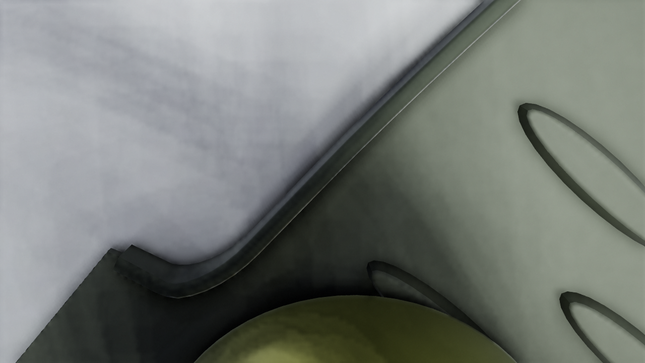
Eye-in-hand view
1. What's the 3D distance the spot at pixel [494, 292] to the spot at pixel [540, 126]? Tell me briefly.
About 1.1 inches.
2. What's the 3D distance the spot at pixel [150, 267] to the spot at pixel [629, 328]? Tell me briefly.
About 2.9 inches.
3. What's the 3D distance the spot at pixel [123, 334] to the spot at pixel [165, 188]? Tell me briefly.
About 1.0 inches.
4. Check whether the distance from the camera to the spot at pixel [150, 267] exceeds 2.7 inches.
Yes
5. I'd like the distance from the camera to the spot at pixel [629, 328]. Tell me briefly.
That's 3.8 inches.
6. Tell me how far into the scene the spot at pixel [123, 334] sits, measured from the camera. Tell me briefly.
Around 4.0 inches.
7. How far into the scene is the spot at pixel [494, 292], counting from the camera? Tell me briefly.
About 3.8 inches.
